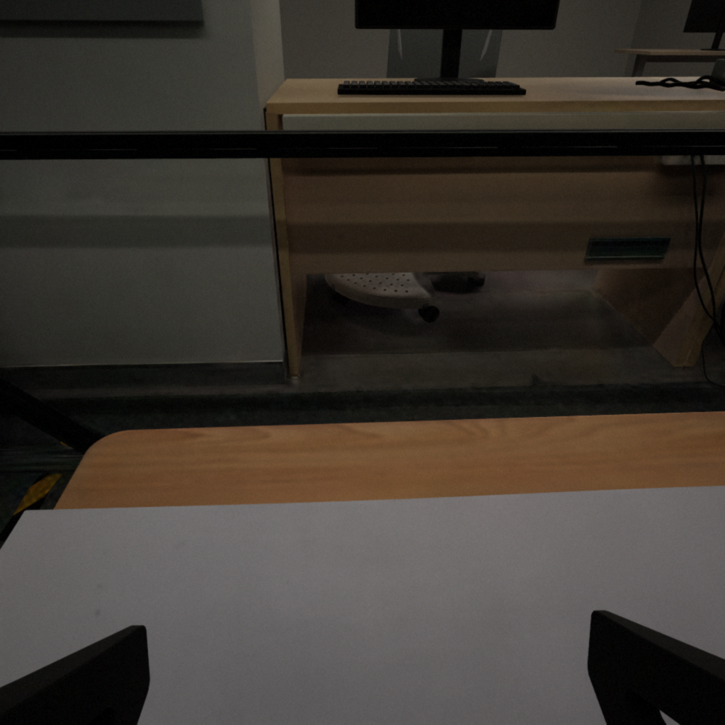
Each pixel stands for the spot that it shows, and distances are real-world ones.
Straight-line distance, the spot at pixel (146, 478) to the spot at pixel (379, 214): 104.4 cm.
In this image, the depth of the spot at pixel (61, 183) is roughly 116.7 cm.
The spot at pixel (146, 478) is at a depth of 35.4 cm.
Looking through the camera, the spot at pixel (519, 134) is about 87.3 cm away.
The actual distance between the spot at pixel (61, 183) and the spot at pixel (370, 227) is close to 71.0 cm.
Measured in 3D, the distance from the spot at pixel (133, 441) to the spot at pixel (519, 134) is 78.6 cm.
